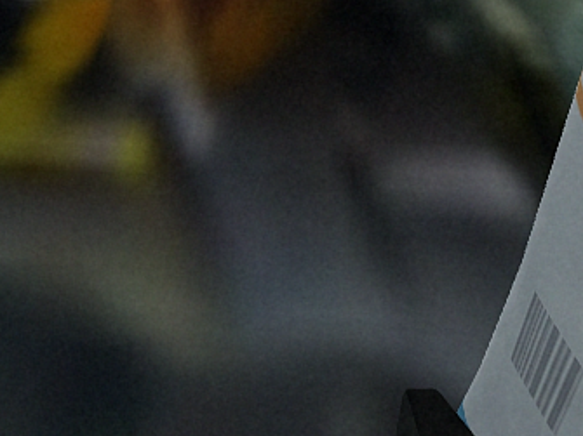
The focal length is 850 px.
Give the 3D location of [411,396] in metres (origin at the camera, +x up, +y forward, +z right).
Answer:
(-0.022, 0.108, 0.015)

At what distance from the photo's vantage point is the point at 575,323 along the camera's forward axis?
0.458 feet

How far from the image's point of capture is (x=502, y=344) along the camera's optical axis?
16.7cm

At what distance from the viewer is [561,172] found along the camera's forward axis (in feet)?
0.456

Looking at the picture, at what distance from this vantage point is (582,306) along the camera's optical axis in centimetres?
13.7

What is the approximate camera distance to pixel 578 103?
133mm

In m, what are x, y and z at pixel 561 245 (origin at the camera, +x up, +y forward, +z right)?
(-0.004, 0.141, 0.043)

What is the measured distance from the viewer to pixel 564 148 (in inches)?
5.43

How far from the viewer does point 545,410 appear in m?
0.153

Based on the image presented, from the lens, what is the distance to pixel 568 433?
5.78 inches

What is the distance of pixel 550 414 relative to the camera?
0.496 feet
